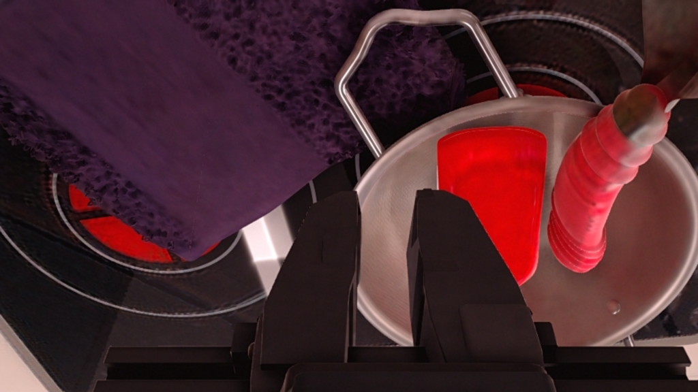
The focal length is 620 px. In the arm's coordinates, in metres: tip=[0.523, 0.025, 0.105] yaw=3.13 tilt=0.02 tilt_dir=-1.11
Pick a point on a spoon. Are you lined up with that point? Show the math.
Spoon: at (592, 188)
Spot straight below the gripper: (379, 166)
Error right in the picture ≈ 0.049 m
Error up in the picture ≈ 0.004 m
Picture right, in the arm's axes = (cos(yaw), sin(yaw)) = (cos(3.13), sin(3.13)) = (-1.000, 0.012)
Picture up, in the arm's axes = (-sin(yaw), cos(yaw)) = (-0.012, -1.000)
Move = error right × picture right + error up × picture up = 0.049 × (-1.000, 0.012) + 0.004 × (-0.012, -1.000) = (-0.049, -0.003) m
Goal = tip + move = (0.523, 0.025) + (-0.049, -0.003) = (0.474, 0.022) m
Length of the move = √((-0.049)² + (-0.003)²) = 0.049 m
Lined up (within 0.02 m)? 0.049 ≥ 0.02, so no
